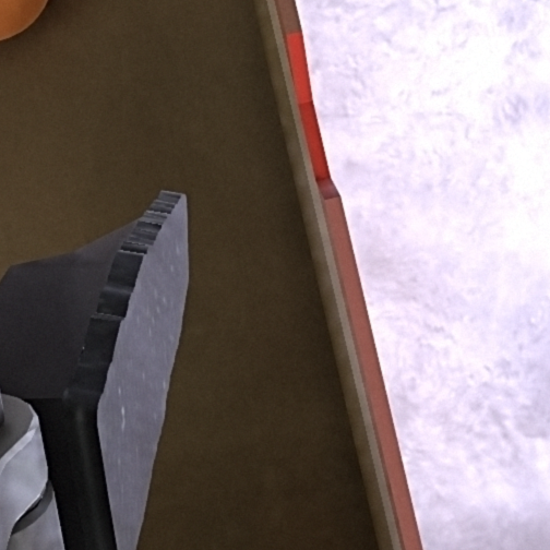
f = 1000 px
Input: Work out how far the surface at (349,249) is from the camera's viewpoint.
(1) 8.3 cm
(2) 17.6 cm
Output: 2
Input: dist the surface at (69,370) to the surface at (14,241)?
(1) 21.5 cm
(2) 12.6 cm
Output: 1
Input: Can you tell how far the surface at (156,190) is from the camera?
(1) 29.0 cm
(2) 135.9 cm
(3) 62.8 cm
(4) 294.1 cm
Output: 1
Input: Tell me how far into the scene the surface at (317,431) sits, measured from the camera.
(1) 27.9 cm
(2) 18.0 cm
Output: 1
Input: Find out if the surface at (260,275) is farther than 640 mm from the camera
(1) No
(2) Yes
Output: 1
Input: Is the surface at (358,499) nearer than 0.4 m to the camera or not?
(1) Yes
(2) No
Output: 1
